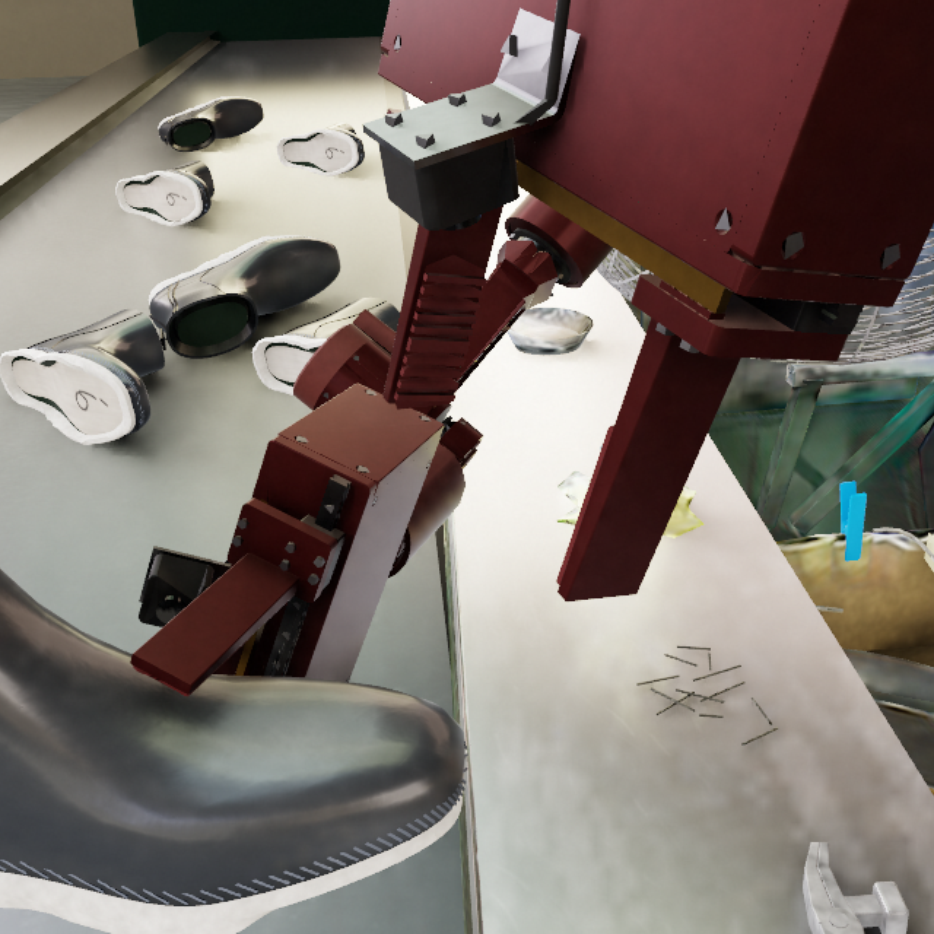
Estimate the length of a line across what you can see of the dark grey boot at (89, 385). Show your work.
True size: about 14.0 cm
Edge pixels: (30, 407), (164, 358)
Size in pixels = sqrt((164 - 30)^2 + (407 - 358)^2) = 143 px
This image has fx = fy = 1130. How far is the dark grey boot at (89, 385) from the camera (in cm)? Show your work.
Depth = focal length * true size / size in pixels = 1130 * 14.0 / 143 = 110.6 cm
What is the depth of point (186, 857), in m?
0.341
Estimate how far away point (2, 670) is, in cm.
34.3
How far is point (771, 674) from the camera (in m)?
0.649
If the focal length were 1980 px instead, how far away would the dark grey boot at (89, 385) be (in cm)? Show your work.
Depth = focal length * true size / size in pixels = 1980 * 14.0 / 143 = 193.8 cm
